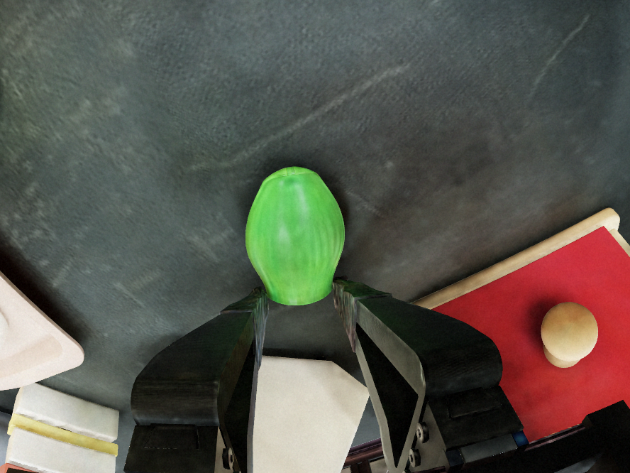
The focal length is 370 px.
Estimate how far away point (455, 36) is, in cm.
8.5
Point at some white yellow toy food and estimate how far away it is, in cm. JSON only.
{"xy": [105, 445], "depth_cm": 20.6}
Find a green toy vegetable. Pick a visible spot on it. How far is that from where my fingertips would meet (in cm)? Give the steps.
Where the fingertips would meet: at (299, 289), depth ≈ 14.9 cm
Green toy vegetable: at (282, 258), depth ≈ 12.1 cm
Ahead = object depth - fingertip depth = 12.1 - 14.9 = -2.8 cm
Right of the fingertips ≈ -0.6 cm
Down from the fingertips ≈ -1.1 cm
Straight-line distance = √(ahead² + right² + down²) = √((-2.8)² + (-0.6)² + (-1.1)²) = 3.1 cm
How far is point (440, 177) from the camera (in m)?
0.124
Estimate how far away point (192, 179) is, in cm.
11.1
